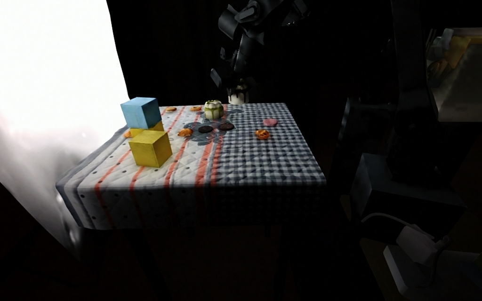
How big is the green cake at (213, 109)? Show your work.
Physical size: about 6.6 cm
Opposite edges: (204, 111), (223, 108)
Size in pixels = sqrt((223 - 204)^2 + (111 - 108)^2) = 19 px
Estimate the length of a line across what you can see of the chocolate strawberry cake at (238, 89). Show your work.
Physical size: about 7.1 cm
Opposite edges: (238, 80), (238, 104)
Size in pixels = 104 - 80 = 24 px
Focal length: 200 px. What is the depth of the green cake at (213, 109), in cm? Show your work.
Depth = focal length * physical size / size in pixels = 200 * 6.6 / 19 = 69.5 cm
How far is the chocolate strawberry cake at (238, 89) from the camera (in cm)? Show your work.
Depth = focal length * physical size / size in pixels = 200 * 7.1 / 24 = 59.2 cm
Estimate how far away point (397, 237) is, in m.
0.413
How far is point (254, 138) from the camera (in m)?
0.552
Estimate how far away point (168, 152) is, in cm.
48.0
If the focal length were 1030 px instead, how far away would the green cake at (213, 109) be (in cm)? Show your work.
Depth = focal length * physical size / size in pixels = 1030 * 6.6 / 19 = 357.8 cm
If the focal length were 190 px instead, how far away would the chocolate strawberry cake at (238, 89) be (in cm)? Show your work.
Depth = focal length * physical size / size in pixels = 190 * 7.1 / 24 = 56.2 cm
